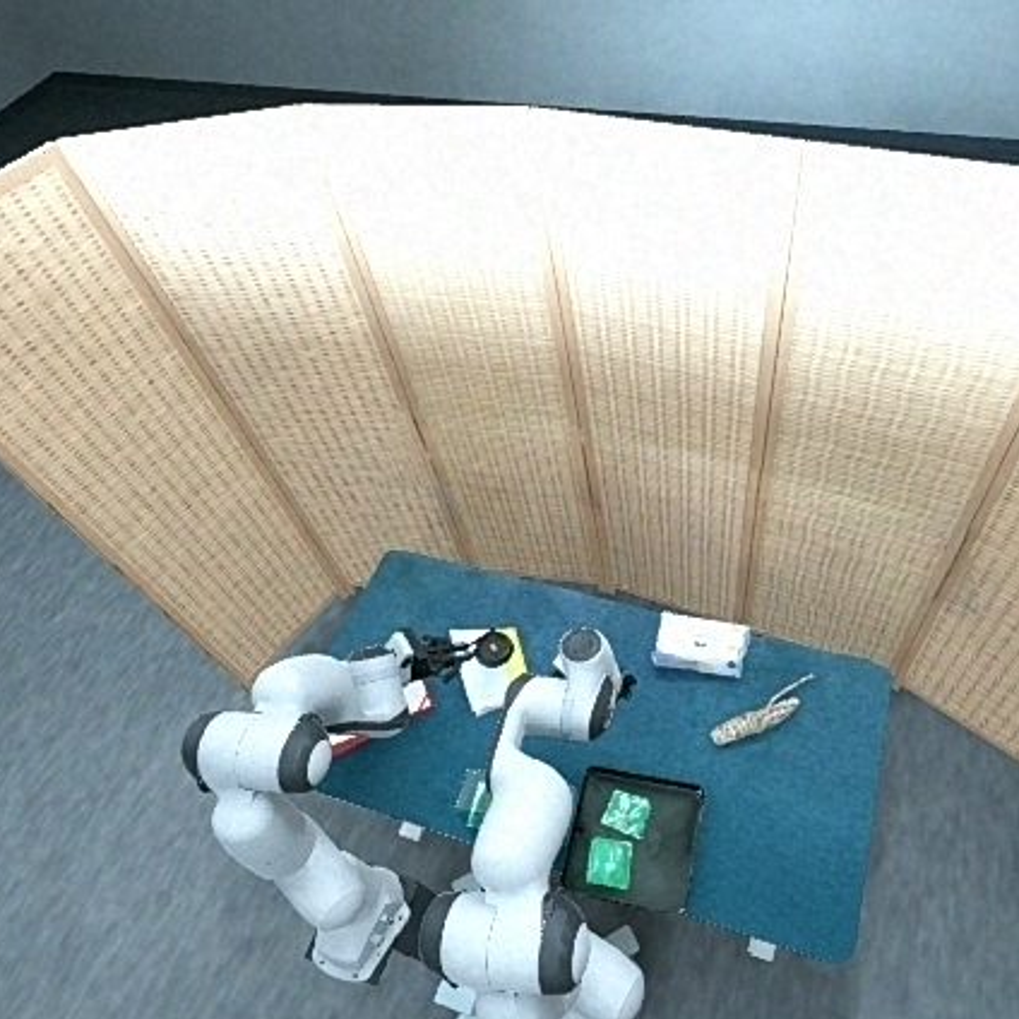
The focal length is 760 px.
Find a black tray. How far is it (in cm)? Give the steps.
Pixel: (664, 832)
Opposite edges: (621, 903), (646, 776)
Span in pixels = sqrt((646 - 621)^2 + (903 - 776)^2) = 129 px
Actual span ≈ 27.2 cm
Depth = focal length * actual span / span in pixels = 760 * 27.2 / 129 = 160.2 cm
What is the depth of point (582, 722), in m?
1.209
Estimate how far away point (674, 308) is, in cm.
166.6
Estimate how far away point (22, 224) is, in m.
1.548
